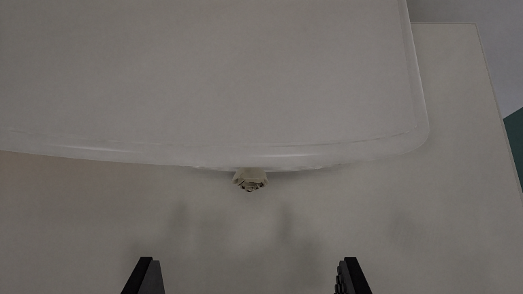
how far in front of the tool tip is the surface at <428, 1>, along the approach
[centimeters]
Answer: Approx. 26.5 centimeters.
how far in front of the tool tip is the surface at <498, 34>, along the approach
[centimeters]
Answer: Approx. 29.0 centimeters.
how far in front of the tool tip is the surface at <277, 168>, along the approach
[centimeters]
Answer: Approx. 10.7 centimeters.
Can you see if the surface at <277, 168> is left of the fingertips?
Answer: No.
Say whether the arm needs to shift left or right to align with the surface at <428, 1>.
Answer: The surface at <428, 1>? right.
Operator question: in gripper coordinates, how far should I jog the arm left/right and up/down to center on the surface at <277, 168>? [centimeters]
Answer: Shift 1.7 centimeters right and 1.5 centimeters down.
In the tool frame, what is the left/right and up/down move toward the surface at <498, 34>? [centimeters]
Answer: Move 27.6 centimeters right and 5.7 centimeters up.
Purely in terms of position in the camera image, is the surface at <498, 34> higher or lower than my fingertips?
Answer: In the camera image, the surface at <498, 34> appears higher than the fingertips.
